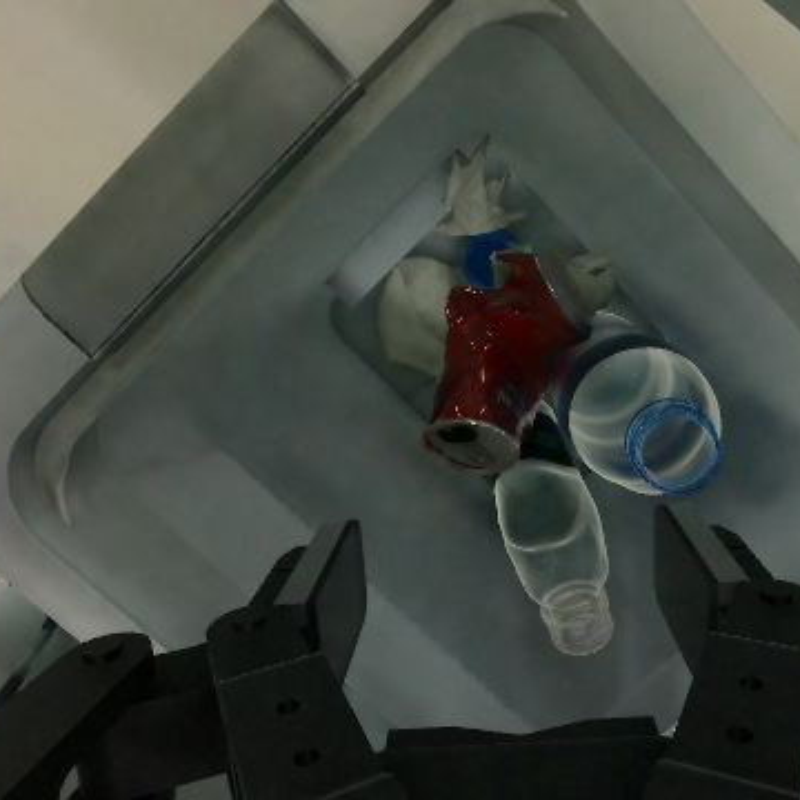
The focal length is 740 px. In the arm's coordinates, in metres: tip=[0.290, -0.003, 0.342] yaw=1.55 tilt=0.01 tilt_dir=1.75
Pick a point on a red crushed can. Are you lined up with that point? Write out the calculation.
Red crushed can: pixel (485, 385)
Spot straight below the gripper: (493, 357)
Error right in the picture ≈ -0.005 m
Error up in the picture ≈ -0.012 m
Picture right, in the arm's axes = (cos(yaw), sin(yaw)) = (cos(1.55), sin(1.55)) = (0.021, 1.000)
Picture up, in the arm's axes = (-sin(yaw), cos(yaw)) = (-1.000, 0.021)
Move = error right × picture right + error up × picture up = -0.005 × (0.021, 1.000) + (-0.012) × (-1.000, 0.021) = (0.012, -0.005) m
Target = tip + move = (0.290, -0.003) + (0.012, -0.005) = (0.302, -0.008) m
Distance to move = √(0.012² + (-0.005)²) = 0.013 m
Lined up (within 0.02 m)? 0.013 < 0.02, so yes
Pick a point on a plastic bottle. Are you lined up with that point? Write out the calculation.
Plastic bottle: pixel (647, 390)
Spot straight below the gripper: (493, 357)
Error right in the picture ≈ 0.061 m
Error up in the picture ≈ -0.001 m
Picture right, in the arm's axes = (cos(yaw), sin(yaw)) = (cos(1.55), sin(1.55)) = (0.021, 1.000)
Picture up, in the arm's axes = (-sin(yaw), cos(yaw)) = (-1.000, 0.021)
Move = error right × picture right + error up × picture up = 0.061 × (0.021, 1.000) + (-0.001) × (-1.000, 0.021) = (0.002, 0.061) m
Target = tip + move = (0.290, -0.003) + (0.002, 0.061) = (0.292, 0.058) m
Distance to move = √(0.002² + 0.061²) = 0.061 m
Lined up (within 0.02 m)? 0.061 ≥ 0.02, so no
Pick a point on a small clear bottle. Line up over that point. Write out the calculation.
Small clear bottle: pixel (534, 527)
Spot straight below the gripper: (493, 357)
Error right in the picture ≈ 0.016 m
Error up in the picture ≈ -0.082 m
Picture right, in the arm's axes = (cos(yaw), sin(yaw)) = (cos(1.55), sin(1.55)) = (0.021, 1.000)
Picture up, in the arm's axes = (-sin(yaw), cos(yaw)) = (-1.000, 0.021)
Move = error right × picture right + error up × picture up = 0.016 × (0.021, 1.000) + (-0.082) × (-1.000, 0.021) = (0.082, 0.014) m
Target = tip + move = (0.290, -0.003) + (0.082, 0.014) = (0.372, 0.011) m
Distance to move = √(0.082² + 0.014²) = 0.083 m
Lined up before the move (within 0.02 m)? 0.083 ≥ 0.02, so no
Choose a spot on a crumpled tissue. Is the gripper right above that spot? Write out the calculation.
Crumpled tissue: pixel (461, 181)
Spot straight below the gripper: (493, 357)
Error right in the picture ≈ -0.012 m
Error up in the picture ≈ 0.090 m
Picture right, in the arm's axes = (cos(yaw), sin(yaw)) = (cos(1.55), sin(1.55)) = (0.021, 1.000)
Picture up, in the arm's axes = (-sin(yaw), cos(yaw)) = (-1.000, 0.021)
Move = error right × picture right + error up × picture up = -0.012 × (0.021, 1.000) + 0.090 × (-1.000, 0.021) = (-0.090, -0.010) m
Target = tip + move = (0.290, -0.003) + (-0.090, -0.010) = (0.200, -0.013) m
Distance to move = √((-0.090)² + (-0.010)²) = 0.091 m
Lined up (within 0.02 m)? 0.091 ≥ 0.02, so no
